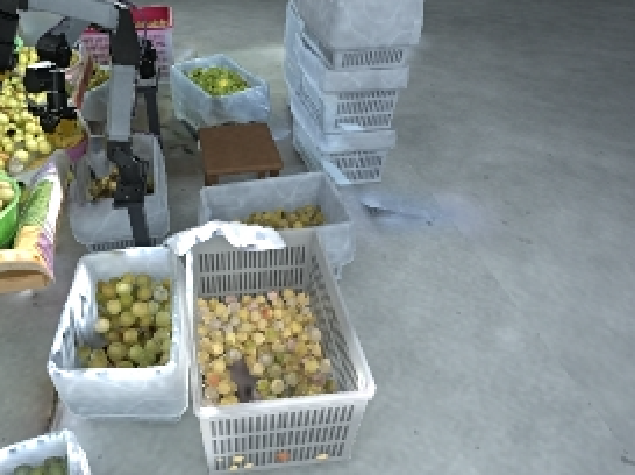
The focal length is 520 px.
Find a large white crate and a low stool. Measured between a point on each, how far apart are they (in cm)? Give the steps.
Large white crate: at (303, 250), depth ≈ 142.3 cm
Low stool: at (231, 154), depth ≈ 174.8 cm
Difference in the image plane ≈ 37.9 cm
Depth difference = 174.8 − 142.3 = 32.5 cm
Straight-line distance = √(difference in the image plane² + depth difference²) = √(37.9² + 32.5²) = 49.9 cm
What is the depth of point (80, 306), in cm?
130.6
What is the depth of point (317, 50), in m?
1.873
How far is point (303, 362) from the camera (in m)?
1.332
